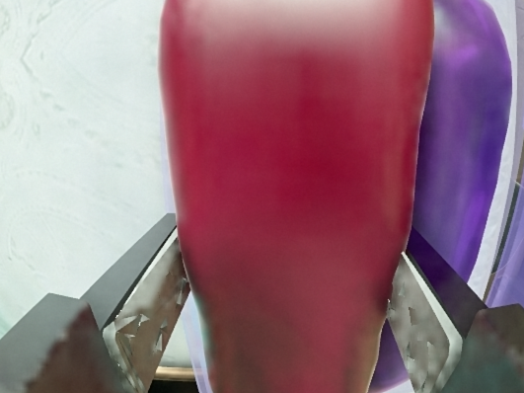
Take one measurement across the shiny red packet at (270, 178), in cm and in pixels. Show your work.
Physical span ~ 4.2 cm
Edge pixels: (168, 169), (414, 191)
Span in pixels = sqrt((414 - 168)**2 + (191 - 169)**2) = 247 px
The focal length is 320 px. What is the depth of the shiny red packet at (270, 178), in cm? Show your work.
Depth = focal length * physical span / span in pixels = 320 * 4.2 / 247 = 5.4 cm
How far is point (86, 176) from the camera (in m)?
0.133
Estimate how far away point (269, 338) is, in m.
0.061
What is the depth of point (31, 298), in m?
0.149
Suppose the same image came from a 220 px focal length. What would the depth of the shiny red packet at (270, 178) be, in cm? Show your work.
Depth = focal length * physical span / span in pixels = 220 * 4.2 / 247 = 3.7 cm
